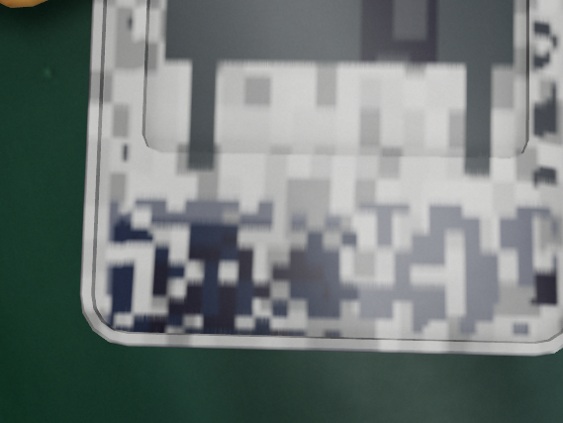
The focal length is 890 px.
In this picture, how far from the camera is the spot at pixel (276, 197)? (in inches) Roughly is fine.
6
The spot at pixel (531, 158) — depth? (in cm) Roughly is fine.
14
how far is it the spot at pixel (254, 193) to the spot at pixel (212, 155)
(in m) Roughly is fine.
0.01
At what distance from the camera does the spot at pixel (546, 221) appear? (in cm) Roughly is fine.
14
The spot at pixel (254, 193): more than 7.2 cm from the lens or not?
yep
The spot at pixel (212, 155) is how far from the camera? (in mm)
144
